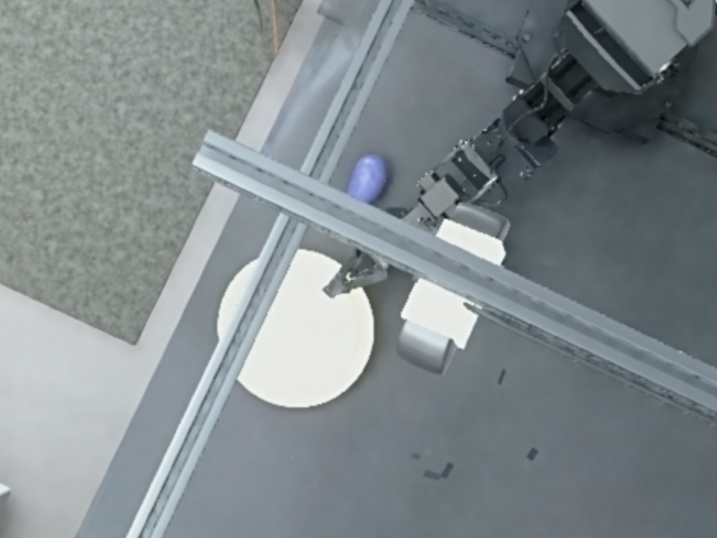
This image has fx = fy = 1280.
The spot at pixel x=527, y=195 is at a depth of one hundred fifty-two centimetres.
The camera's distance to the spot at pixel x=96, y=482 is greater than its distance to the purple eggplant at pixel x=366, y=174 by sixty-nine centimetres.
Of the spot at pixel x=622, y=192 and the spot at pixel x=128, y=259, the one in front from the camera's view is the spot at pixel x=622, y=192.
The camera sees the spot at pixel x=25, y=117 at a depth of two hundred nineteen centimetres.
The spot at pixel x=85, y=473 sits two hundred sixteen centimetres from the camera.
